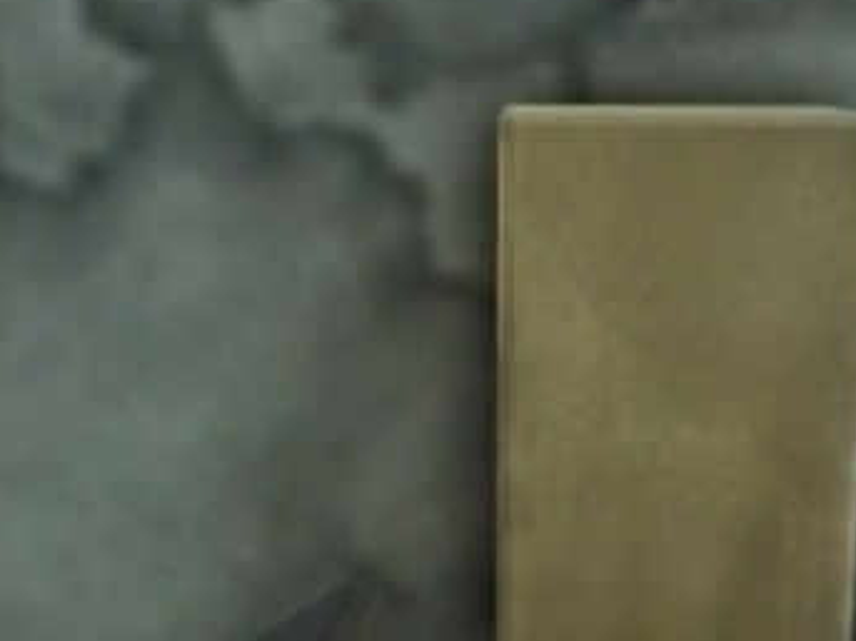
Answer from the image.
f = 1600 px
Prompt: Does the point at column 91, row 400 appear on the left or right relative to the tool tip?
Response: Left.

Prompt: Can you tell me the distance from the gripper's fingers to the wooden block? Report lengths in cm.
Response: 1.1cm.

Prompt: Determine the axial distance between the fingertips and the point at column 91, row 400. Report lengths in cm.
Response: 2.5cm.

